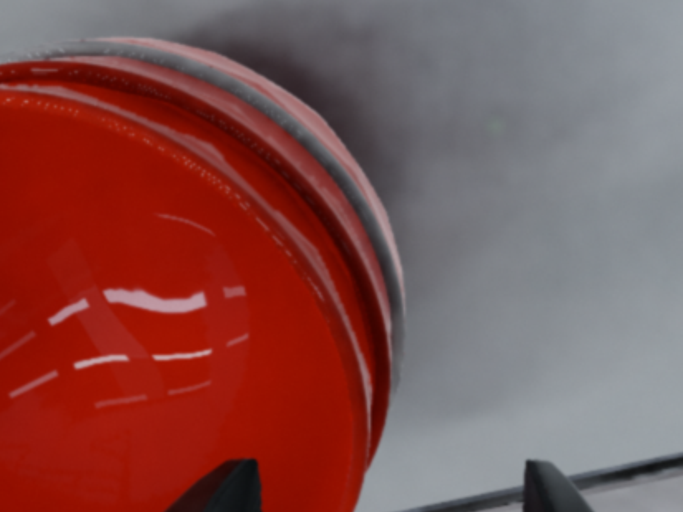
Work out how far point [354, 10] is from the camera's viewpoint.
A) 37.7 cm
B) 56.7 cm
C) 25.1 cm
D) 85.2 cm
C
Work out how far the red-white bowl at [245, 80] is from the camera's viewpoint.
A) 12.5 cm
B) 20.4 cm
B
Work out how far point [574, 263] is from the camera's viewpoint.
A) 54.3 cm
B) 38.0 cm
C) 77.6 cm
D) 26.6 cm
D
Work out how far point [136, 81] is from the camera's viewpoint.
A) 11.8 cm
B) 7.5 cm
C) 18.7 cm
C
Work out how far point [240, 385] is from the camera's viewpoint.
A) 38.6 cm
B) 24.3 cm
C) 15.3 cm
B
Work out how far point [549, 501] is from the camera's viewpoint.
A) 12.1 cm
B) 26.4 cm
A
